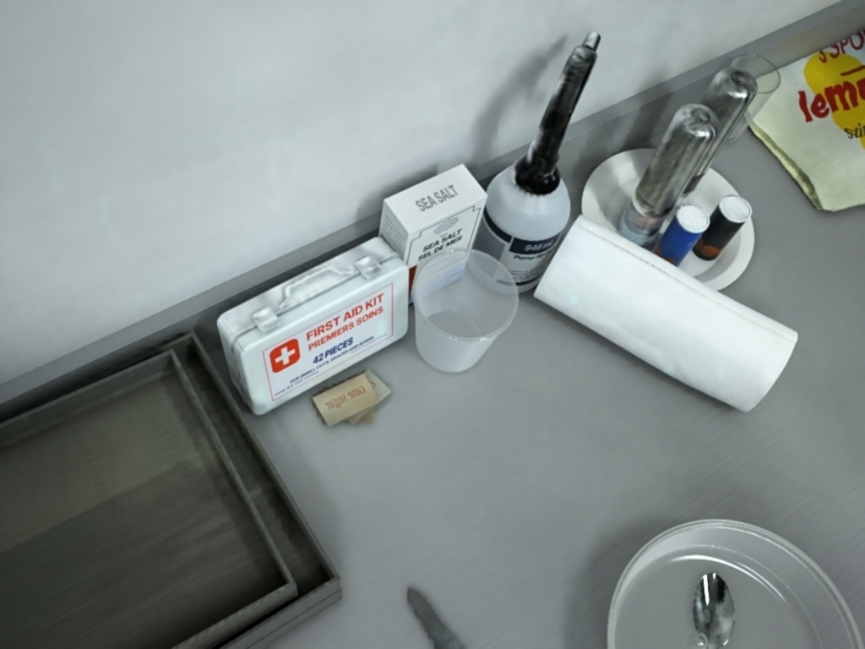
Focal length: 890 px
Determine whether the clear plastic cup at pixel <450, 303> is narrower than 6.9 centimeters. (Y/N) Answer: N.
How wide does the hand have to open to take the white paper towel roll at pixel <667, 320>? [centimeters] No need to be exact. Number only. Answer: 11
Need depth of the steel grinder at pixel <662, 186> from the camera. [centimeters] No need to be exact. Number only. Answer: 103
What would a ruler say the white paper towel roll at pixel <667, 320> is, lengthwise? [centimeters] No need to be exact. Number only. Answer: 28
How far away does the black spice shaker at pixel <726, 220> sit from the point where this was shot? [centimeters] No need to be exact. Number only. Answer: 107
